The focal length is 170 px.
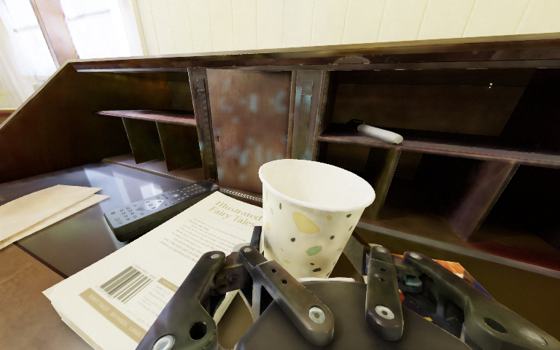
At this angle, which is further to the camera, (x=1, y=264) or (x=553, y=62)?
(x=1, y=264)

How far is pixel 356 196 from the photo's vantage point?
0.143 meters

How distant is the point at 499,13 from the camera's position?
34.1cm

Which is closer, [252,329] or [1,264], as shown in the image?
[252,329]

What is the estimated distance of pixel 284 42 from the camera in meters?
0.493

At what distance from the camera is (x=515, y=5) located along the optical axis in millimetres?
330

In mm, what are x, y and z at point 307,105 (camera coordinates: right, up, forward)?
(42, 108, 262)

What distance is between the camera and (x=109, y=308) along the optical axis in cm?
13.5

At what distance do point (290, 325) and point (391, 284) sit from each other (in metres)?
0.048

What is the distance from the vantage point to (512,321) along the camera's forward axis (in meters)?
0.065

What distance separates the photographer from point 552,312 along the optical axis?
0.172 meters

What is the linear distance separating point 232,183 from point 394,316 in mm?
337

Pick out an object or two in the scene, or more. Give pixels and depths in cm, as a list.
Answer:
- white patterned coffee cup [318,230]: 10.3 cm
- white marker [392,138]: 23.4 cm
- beige folded paper [25,211]: 26.9 cm

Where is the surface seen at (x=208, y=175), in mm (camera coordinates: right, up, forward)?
(-168, -1, 397)

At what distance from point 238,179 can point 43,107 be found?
0.480m

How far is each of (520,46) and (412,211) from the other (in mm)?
248

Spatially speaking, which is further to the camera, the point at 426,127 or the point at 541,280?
the point at 426,127

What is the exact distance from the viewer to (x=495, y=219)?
307 mm
